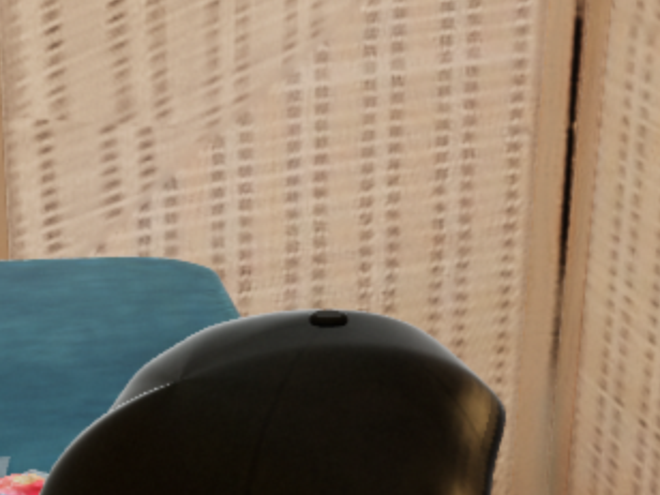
Q: If I'm looking through this camera, how far away is the spot at 307,268?
A. 585.2 centimeters
B. 56.2 centimeters
C. 122.8 centimeters
D. 268.1 centimeters
A: C
Q: How far is the spot at 393,1 from me, looking through this camera?
A. 58.7 centimeters
B. 116.0 centimeters
A: B
Q: Check: the spot at 268,350 nearer than 100 centimeters to camera?
A. Yes
B. No
A: A
Q: quick q: the spot at 588,459 farther from cam than the spot at 189,356?
A. No
B. Yes
A: B
Q: Along the viewing direction, how far away is the spot at 547,153?
A. 350.4 centimeters
B. 201.5 centimeters
C. 609.3 centimeters
D. 115.9 centimeters
A: D
Q: Say the depth of the spot at 78,151.
A. 125.4 centimeters
B. 275.5 centimeters
A: A
Q: Let me check the distance from the spot at 307,268 to the spot at 78,151.
A. 20.8 centimeters
B. 31.9 centimeters
A: A
